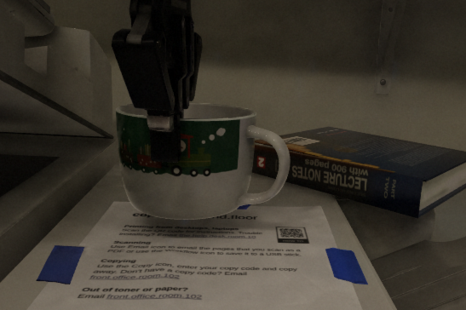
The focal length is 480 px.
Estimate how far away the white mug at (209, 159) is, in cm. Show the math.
Real size ≈ 14.0 cm
Edges: (119, 162), (289, 158)
Apparent size = √((289 − 119)² + (162 − 158)²) = 170 px
Depth = focal length × real size / apparent size = 480 × 14.0 / 170 = 39.5 cm
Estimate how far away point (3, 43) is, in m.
0.37
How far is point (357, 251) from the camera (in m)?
0.42
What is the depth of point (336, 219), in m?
0.49
